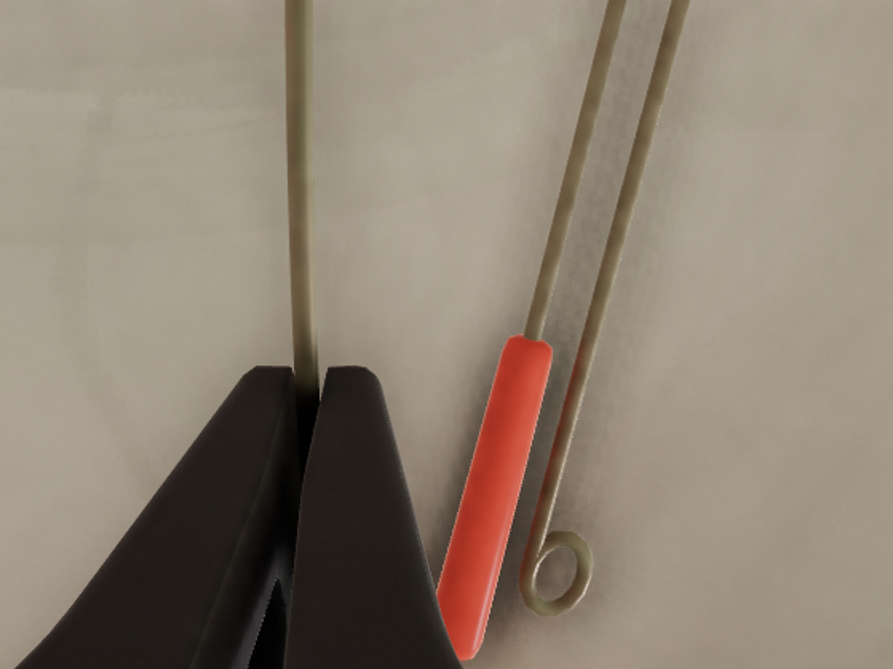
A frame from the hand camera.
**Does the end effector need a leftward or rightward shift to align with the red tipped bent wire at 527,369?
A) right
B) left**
A

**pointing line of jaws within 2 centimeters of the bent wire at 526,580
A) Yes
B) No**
B

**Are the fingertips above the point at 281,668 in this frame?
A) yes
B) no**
A

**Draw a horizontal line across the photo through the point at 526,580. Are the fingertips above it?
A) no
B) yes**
B

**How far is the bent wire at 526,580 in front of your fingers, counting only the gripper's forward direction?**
1.3 centimeters

